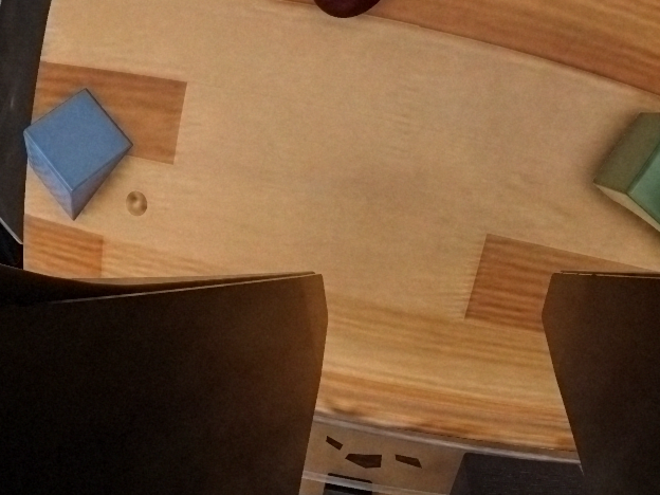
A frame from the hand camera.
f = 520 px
How far forward of the tool tip is the green arch block at 634,181, along the tool axis (cm)? Number only.
Answer: 5.0
Could you work out how far sideways the hand has to go to line up with the green arch block at 634,181 (cm)?
Answer: right by 5.9
Work out how far the gripper fingertips are from the blue block at 80,148. Give it in cm. Number only.
Answer: 13.3
Does the spot at pixel 635,146 lie closer than 7 centimetres to the tips of the claw?
Answer: no
